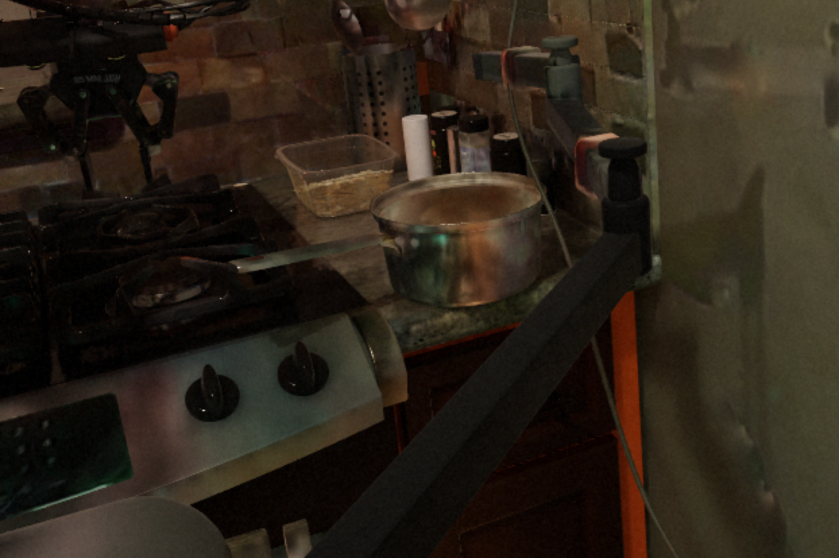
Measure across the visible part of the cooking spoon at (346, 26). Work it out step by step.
True size ≈ 8.1 cm
Opposite edges: (333, 0), (358, 50)
Apparent size = √((358 - 333)² + (50 - 0)²) = 56 px
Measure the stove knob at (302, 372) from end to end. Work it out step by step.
True size ≈ 4.6 cm
Opposite edges: (283, 358), (322, 388)
Apparent size = √((322 - 283)² + (388 - 358)²) = 49 px
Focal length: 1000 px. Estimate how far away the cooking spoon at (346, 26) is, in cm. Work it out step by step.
Depth = focal length · true size / apparent size = 1000 · 8.1 / 56 = 144.6 cm
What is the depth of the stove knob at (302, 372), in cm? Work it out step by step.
Depth = focal length · true size / apparent size = 1000 · 4.6 / 49 = 93.9 cm
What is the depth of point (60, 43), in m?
0.80
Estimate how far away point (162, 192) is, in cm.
128.4
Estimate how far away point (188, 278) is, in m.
1.03
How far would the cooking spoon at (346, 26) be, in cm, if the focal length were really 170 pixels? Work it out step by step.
Depth = focal length · true size / apparent size = 170 · 8.1 / 56 = 24.6 cm
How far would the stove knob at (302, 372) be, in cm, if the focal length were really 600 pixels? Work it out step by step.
Depth = focal length · true size / apparent size = 600 · 4.6 / 49 = 56.3 cm
